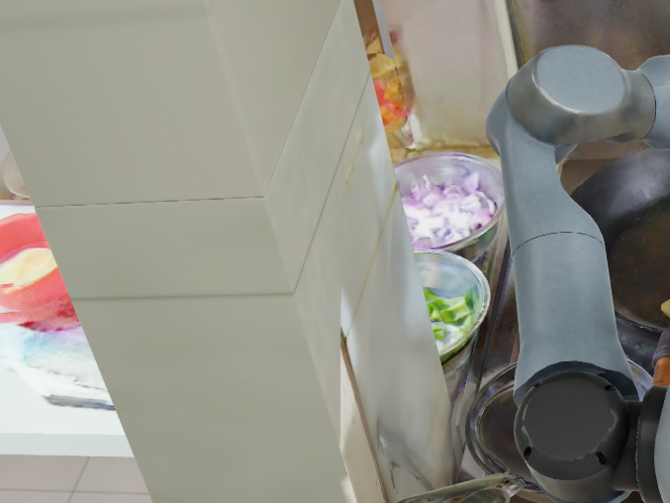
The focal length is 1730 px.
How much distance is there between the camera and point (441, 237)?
7.763ft

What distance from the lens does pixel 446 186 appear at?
2454 mm

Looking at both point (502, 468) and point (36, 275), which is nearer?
point (502, 468)

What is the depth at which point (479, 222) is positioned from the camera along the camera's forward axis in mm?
2380

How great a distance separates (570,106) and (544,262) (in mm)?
163

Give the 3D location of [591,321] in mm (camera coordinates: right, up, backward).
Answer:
(228, -62, -1546)

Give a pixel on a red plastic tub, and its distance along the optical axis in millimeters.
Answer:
(15, 294), 2500 millimeters

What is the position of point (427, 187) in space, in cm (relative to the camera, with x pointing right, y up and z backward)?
(13.1, 9.1, -246.2)

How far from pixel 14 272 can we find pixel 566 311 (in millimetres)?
1211

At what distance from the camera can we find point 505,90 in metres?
1.689

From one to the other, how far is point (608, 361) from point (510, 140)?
26.4cm

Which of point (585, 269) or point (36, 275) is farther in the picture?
point (36, 275)

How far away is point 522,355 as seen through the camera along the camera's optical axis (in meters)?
1.555

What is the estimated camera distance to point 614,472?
1487 mm

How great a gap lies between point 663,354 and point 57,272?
36.88 inches

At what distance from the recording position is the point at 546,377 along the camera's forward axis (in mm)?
1519

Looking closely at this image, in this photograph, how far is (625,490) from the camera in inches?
59.54
